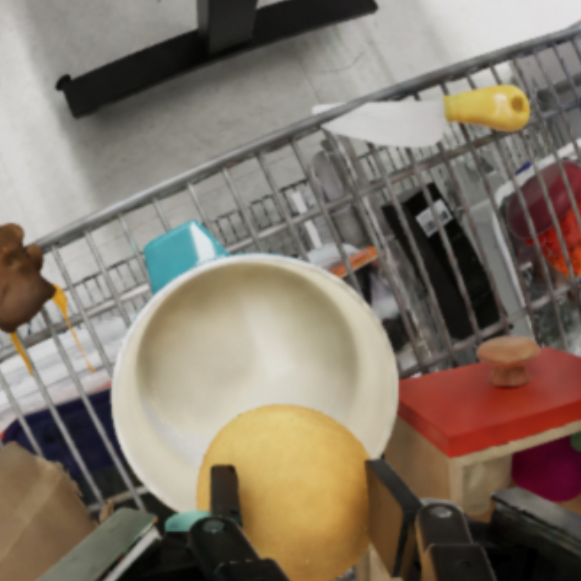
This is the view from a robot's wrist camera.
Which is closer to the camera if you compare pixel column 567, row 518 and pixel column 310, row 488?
pixel column 567, row 518

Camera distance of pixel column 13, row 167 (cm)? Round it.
92

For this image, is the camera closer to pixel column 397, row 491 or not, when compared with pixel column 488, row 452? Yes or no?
Yes

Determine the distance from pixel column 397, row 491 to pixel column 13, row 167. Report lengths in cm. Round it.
101

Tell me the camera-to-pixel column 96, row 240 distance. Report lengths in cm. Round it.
96

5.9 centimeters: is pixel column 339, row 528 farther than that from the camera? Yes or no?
Yes

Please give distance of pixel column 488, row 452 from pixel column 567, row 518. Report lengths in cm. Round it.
10

